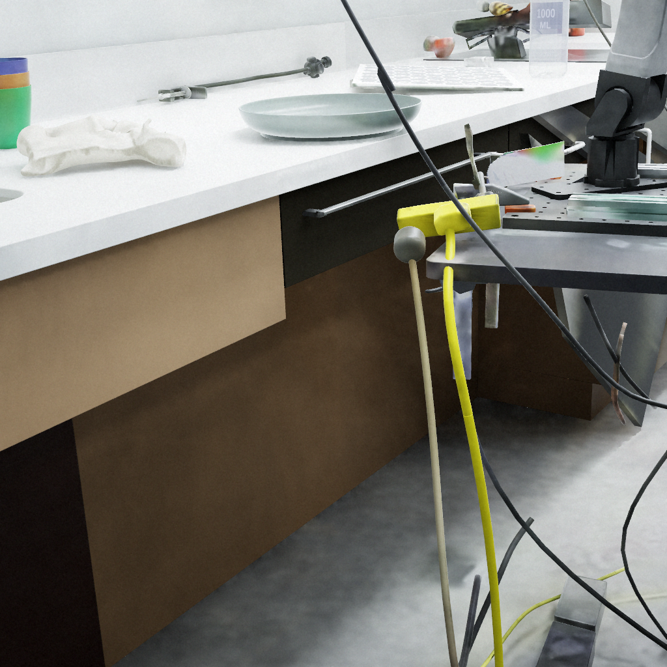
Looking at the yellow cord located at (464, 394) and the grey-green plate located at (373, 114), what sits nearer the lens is the yellow cord.
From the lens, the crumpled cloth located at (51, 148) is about 1.16 m away.
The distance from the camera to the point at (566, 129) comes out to 1.82 m.
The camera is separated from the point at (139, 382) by 1.05 m.
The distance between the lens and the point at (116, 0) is 1.74 m.
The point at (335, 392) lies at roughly 2.14 m from the camera.
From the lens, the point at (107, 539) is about 1.65 m away.
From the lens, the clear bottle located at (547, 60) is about 1.93 m away.
